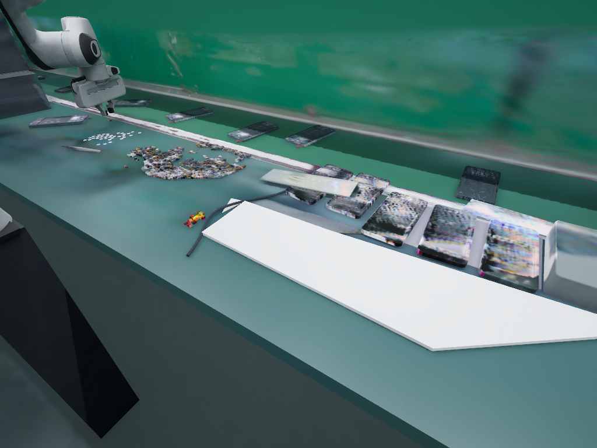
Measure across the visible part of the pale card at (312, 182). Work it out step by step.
Actual size ≈ 22.3 cm
Edge pixels: (265, 175), (353, 189)
Size in the image = √((353 - 265)² + (189 - 175)²) = 89 px
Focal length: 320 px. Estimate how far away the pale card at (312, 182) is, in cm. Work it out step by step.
Distance = focal length × actual size / size in the image = 320 × 22.3 / 89 = 80.2 cm
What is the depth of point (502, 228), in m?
0.599
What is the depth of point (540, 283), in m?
0.499
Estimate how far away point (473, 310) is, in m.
0.455
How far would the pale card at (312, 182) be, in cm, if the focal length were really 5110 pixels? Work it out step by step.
Distance = focal length × actual size / size in the image = 5110 × 22.3 / 89 = 1280.4 cm
